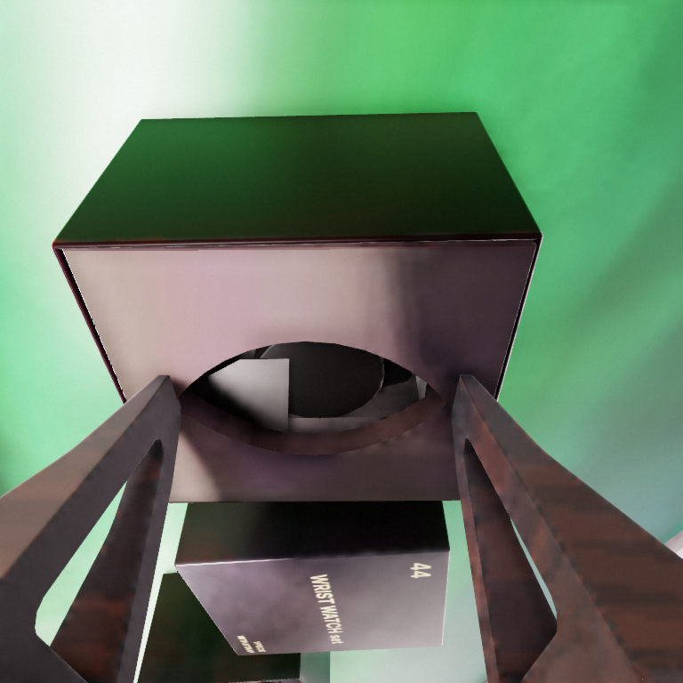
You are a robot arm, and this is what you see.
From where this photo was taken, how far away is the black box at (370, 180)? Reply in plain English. It's about 11.6 centimetres away.
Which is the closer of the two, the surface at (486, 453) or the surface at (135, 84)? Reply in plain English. The closer one is the surface at (486, 453).
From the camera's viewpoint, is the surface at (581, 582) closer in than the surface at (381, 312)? yep
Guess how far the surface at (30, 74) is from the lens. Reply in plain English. Its depth is about 14.0 centimetres.
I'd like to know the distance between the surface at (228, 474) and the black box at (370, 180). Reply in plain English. I'd say 8.9 centimetres.
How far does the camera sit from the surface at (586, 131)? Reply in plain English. Close to 15.1 centimetres.
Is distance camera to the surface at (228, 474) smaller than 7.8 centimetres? nope
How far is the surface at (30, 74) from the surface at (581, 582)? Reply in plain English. About 16.7 centimetres apart.
